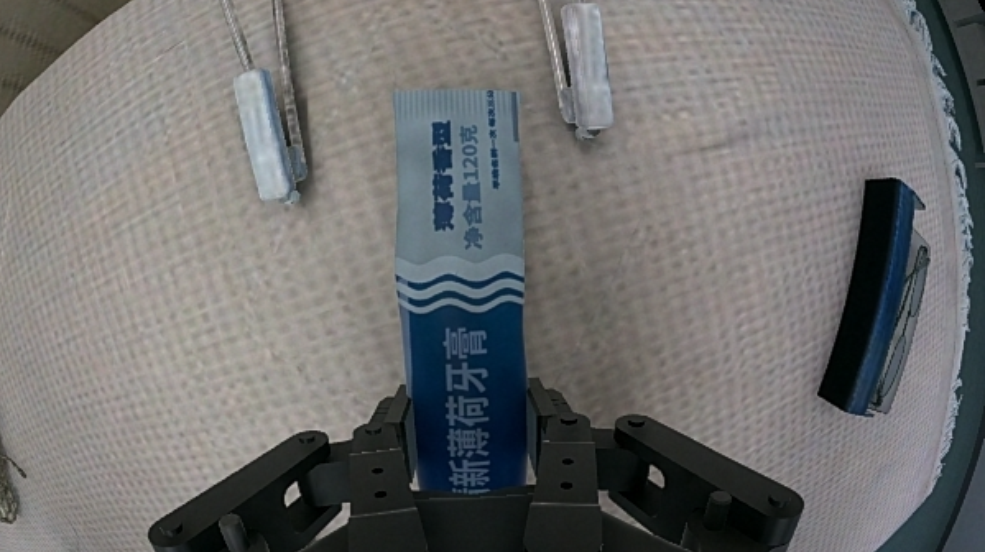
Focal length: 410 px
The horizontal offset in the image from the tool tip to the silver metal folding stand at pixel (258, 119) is 88 mm left.
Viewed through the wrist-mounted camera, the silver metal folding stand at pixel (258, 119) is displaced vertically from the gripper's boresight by 116 mm up.
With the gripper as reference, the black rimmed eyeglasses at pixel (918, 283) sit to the right.
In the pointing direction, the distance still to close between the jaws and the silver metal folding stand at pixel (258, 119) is 16 mm.
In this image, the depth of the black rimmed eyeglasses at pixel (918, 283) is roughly 186 mm.
